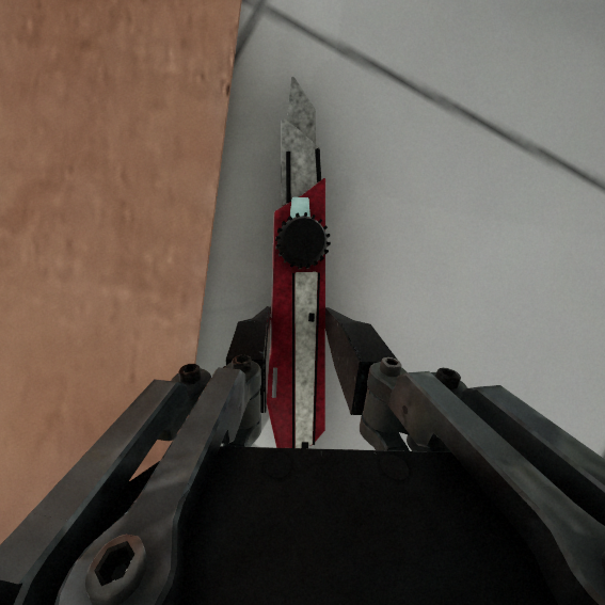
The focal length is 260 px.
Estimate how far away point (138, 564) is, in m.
0.025
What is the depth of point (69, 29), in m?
0.145
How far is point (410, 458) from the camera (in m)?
0.046
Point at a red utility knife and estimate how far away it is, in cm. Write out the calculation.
Position in the image: (290, 311)
Opposite edges: (272, 262), (325, 263)
Size in the image = √((325 − 272)² + (263 − 262)²) = 53 px
Real size ≈ 2.6 cm
Distance = focal length × real size / size in the image = 260 × 2.6 / 53 = 12.8 cm
